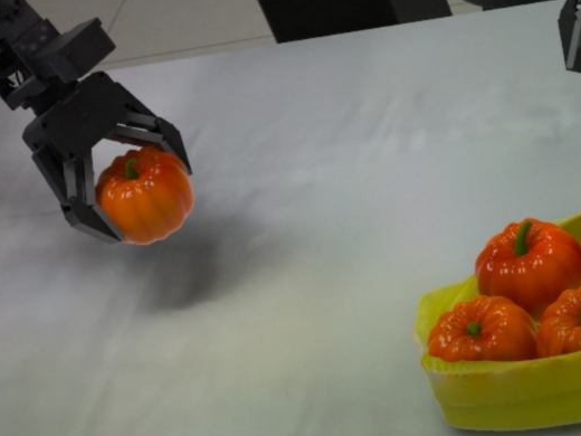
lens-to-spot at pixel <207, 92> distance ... 6.0 ft
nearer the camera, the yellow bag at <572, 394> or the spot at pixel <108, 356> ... the yellow bag at <572, 394>
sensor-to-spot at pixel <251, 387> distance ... 4.8 ft
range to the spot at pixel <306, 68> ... 5.9 ft
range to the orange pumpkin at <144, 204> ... 4.9 ft
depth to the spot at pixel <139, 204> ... 4.9 ft
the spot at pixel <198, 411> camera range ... 4.8 ft
